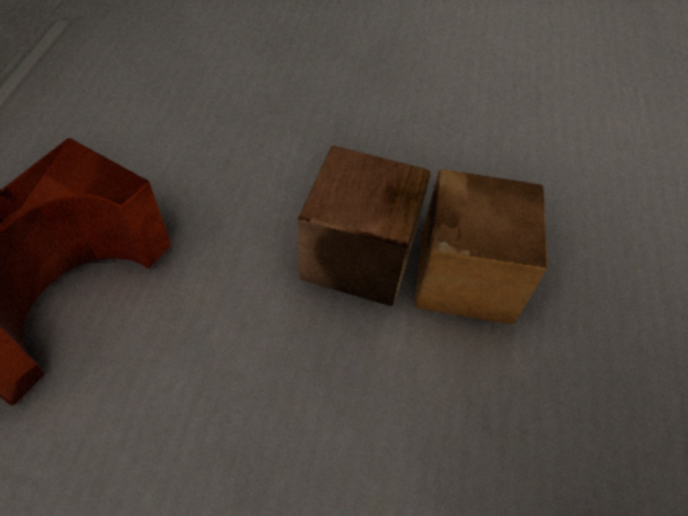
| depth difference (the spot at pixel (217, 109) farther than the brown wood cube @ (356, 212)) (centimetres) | 6.3 |
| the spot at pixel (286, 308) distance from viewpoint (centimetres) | 16.5 |
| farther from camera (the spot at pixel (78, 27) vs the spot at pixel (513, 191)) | spot at pixel (78, 27) |
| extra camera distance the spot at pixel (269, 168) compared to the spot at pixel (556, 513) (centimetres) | 5.9 |
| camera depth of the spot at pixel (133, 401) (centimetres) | 14.7 |
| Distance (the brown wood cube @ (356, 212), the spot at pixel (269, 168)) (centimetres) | 5.9 |
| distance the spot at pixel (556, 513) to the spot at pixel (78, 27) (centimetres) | 24.3 |
